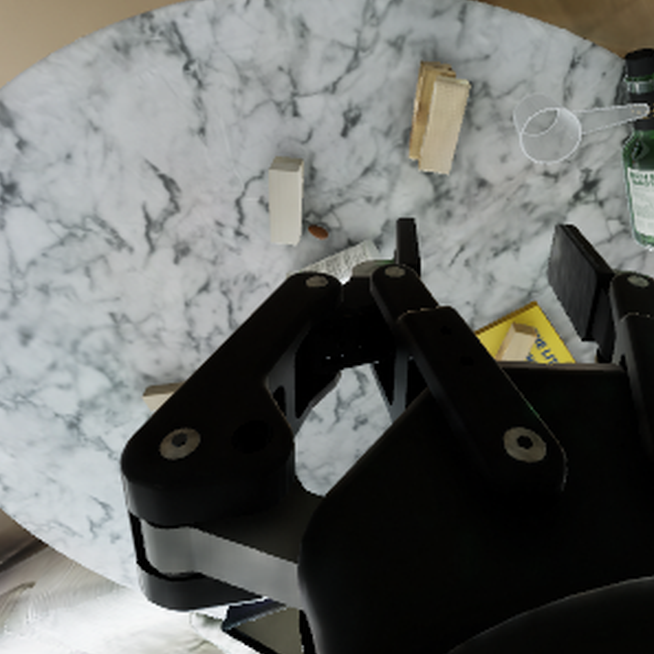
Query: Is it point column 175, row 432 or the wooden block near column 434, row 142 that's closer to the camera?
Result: Point column 175, row 432.
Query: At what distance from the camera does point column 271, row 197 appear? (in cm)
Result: 42.5 centimeters.
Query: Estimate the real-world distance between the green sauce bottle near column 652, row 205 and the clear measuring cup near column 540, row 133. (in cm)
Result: 11.0 centimeters.
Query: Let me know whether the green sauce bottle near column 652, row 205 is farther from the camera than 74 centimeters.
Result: Nope.
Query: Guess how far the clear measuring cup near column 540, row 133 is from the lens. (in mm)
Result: 374 millimeters.
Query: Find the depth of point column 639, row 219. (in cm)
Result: 38.3 centimeters.
